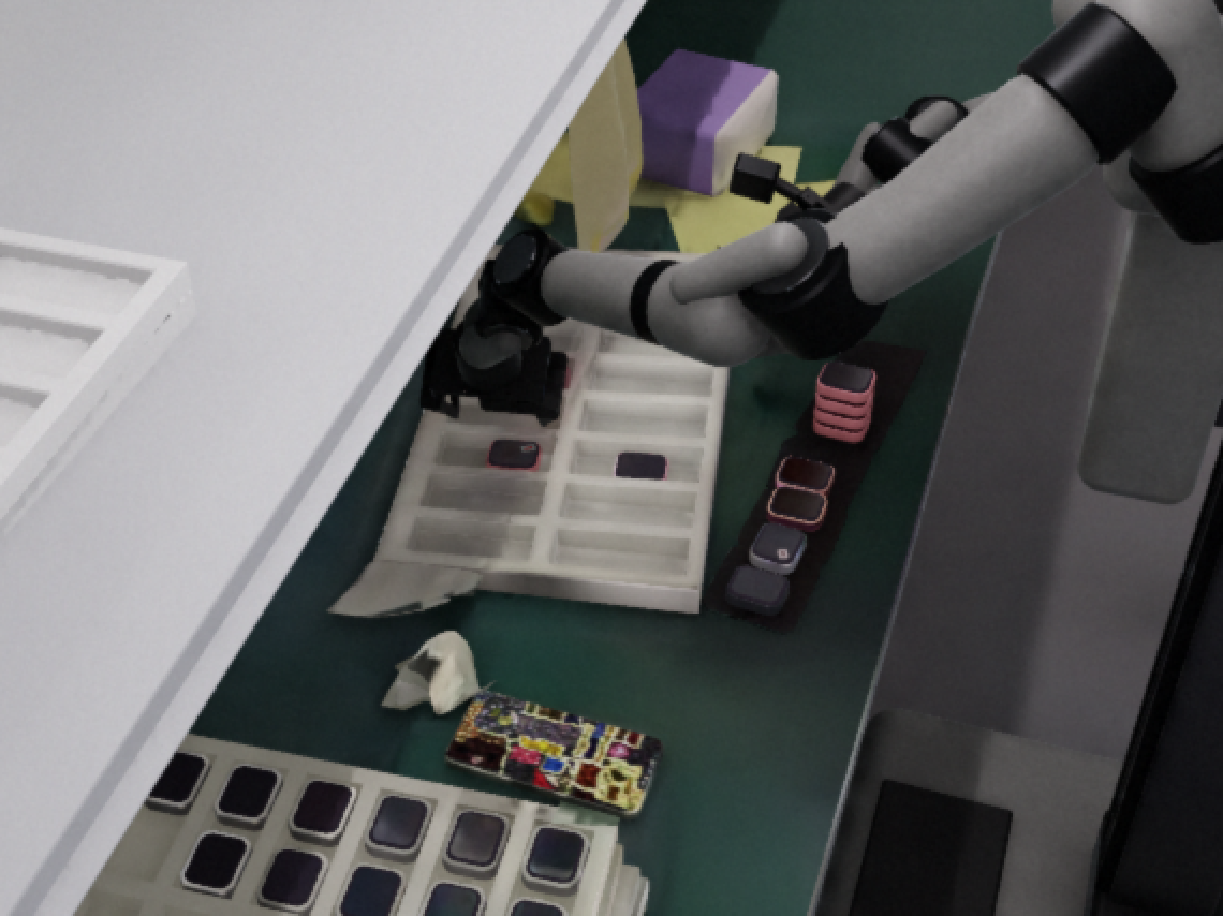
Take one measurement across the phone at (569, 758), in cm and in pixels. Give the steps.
Real size ≈ 16.5 cm
Endpoints: (459, 726), (652, 782)
Apparent size = √((652 - 459)² + (782 - 726)²) = 201 px
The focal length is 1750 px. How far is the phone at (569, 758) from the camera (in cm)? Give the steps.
Distance = focal length × real size / apparent size = 1750 × 16.5 / 201 = 143.7 cm
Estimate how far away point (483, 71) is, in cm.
131.3
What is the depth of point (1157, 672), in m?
1.664
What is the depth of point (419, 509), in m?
1.611
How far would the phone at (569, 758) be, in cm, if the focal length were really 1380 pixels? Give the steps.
Distance = focal length × real size / apparent size = 1380 × 16.5 / 201 = 113.3 cm
